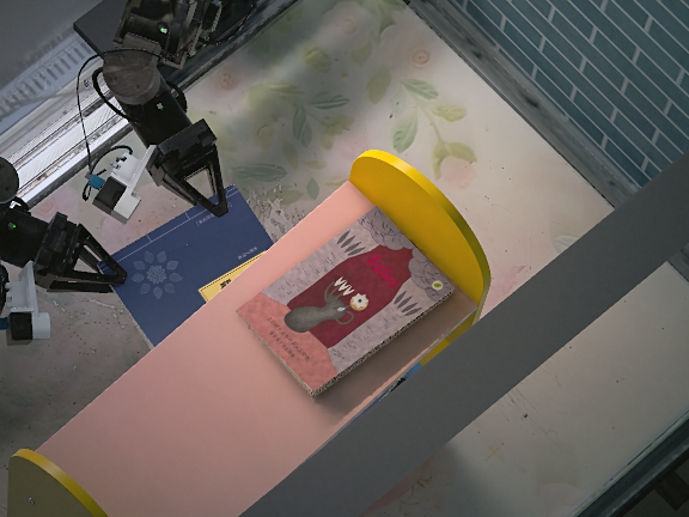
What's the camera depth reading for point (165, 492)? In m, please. 3.73 m
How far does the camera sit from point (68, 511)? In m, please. 3.64 m
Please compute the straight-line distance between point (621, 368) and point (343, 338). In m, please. 0.58 m
